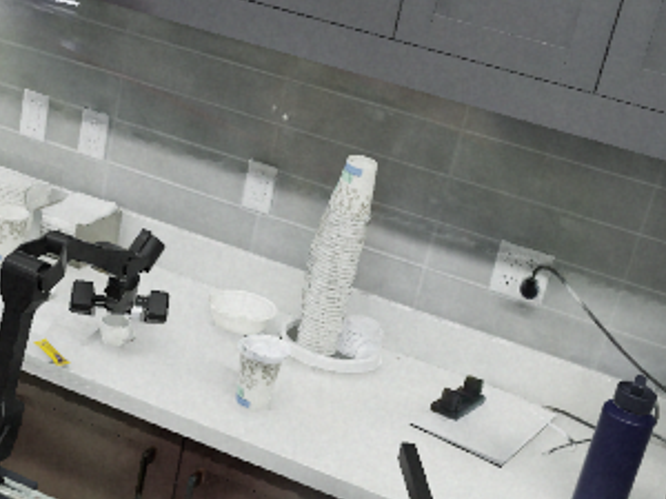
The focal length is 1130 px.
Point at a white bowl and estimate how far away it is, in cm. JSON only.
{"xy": [256, 318], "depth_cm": 250.2}
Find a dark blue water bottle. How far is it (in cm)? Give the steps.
Position in the image: (607, 464)
Endpoints: (588, 445), (641, 464)
Size in the image = √((641 − 588)² + (464 − 445)²) = 56 px
Actual size ≈ 9.1 cm
Depth = focal length × actual size ÷ size in the image = 1130 × 9.1 ÷ 56 = 183.6 cm
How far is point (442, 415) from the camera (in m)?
2.250
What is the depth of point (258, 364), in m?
2.073
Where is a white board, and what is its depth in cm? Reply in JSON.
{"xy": [476, 422], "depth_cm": 225.7}
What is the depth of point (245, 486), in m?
2.069
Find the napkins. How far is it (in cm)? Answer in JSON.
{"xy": [81, 214], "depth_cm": 260.9}
